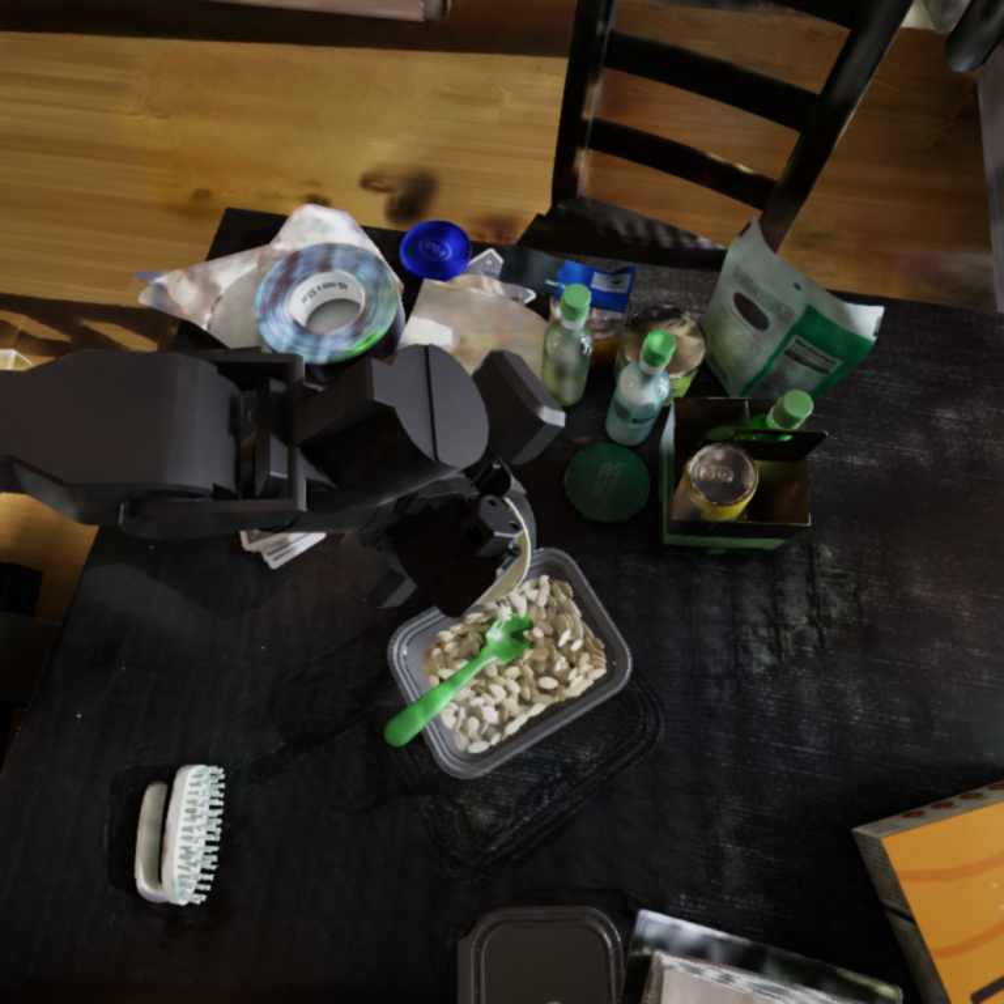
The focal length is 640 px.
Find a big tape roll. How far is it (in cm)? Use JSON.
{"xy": [320, 276], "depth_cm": 70.4}
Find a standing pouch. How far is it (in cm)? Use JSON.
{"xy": [788, 315], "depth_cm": 55.0}
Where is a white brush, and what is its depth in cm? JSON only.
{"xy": [188, 846], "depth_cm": 53.0}
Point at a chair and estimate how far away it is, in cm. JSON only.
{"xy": [603, 49], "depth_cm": 92.5}
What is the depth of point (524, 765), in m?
0.582
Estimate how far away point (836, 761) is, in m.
0.580
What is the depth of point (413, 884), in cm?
55.3
